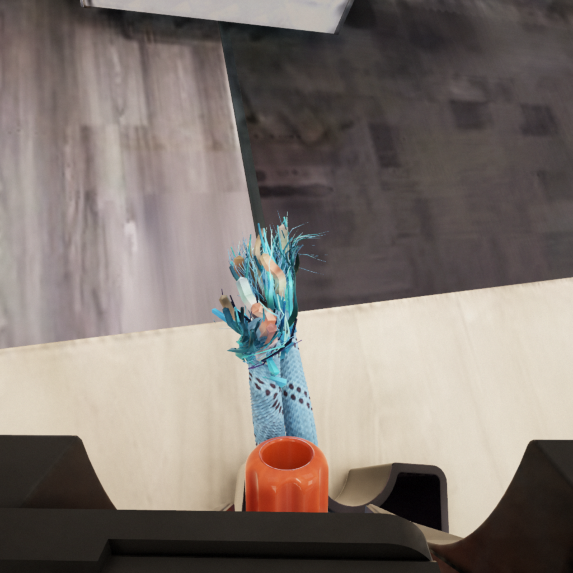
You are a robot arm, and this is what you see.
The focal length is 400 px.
[request] Depth reading at the blue rope at [267, 380]? Give it in cm.
[reply] ~14.9cm
[request] Depth reading at the point at [181, 204]? Give it in cm.
[reply] ~117.7cm
[request] Depth reading at the point at [216, 46]? Give it in cm.
[reply] ~138.3cm
[request] Depth reading at the point at [38, 371]? Give it in cm.
[reply] ~20.8cm
[request] Depth reading at the point at [465, 118]? Give it in cm.
[reply] ~162.4cm
[request] Depth reading at the point at [253, 237]? Give it in cm.
[reply] ~121.0cm
[request] How far off is the point at [141, 338] from whoever took this picture? Give it in cm.
[reply] ~22.6cm
